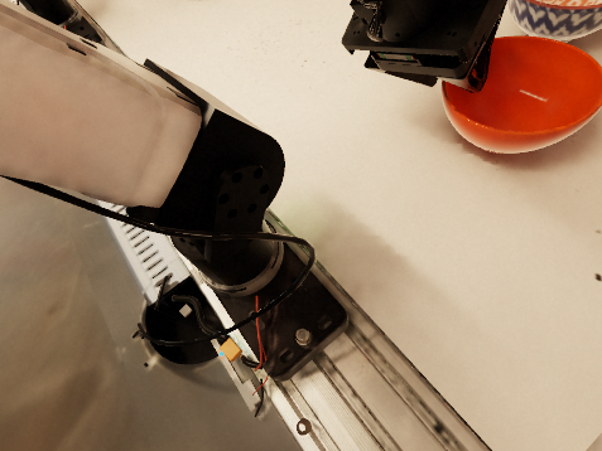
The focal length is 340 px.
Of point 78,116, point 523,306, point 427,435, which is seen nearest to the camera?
point 78,116

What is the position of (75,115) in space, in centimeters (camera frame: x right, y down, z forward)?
(-7.9, -3.9, 12.2)

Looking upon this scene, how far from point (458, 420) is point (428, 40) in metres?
0.238

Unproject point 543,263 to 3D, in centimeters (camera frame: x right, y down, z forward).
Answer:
(17.6, 2.8, 24.2)

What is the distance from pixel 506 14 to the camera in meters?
0.389

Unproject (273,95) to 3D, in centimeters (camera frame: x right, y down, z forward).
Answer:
(-3.2, -15.5, 40.7)

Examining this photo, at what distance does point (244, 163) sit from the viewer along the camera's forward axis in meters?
0.174

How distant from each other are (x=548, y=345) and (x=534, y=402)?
3.7cm

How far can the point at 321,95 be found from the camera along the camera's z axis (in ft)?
1.274

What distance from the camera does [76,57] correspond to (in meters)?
0.117

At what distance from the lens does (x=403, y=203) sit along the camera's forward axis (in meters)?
0.293

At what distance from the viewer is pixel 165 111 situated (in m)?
0.138

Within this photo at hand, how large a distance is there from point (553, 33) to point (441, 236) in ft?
0.761

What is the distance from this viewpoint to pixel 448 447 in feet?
0.682

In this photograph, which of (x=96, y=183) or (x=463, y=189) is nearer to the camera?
(x=96, y=183)

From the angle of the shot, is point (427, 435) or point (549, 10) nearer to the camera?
point (427, 435)

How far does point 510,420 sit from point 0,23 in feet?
0.963

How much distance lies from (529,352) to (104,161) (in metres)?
0.262

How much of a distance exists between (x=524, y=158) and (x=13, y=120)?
336mm

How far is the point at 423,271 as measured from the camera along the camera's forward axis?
259 mm

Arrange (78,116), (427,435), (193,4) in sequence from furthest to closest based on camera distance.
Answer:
(193,4) > (427,435) > (78,116)

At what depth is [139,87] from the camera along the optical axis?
0.132 meters

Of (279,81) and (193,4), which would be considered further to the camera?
(193,4)
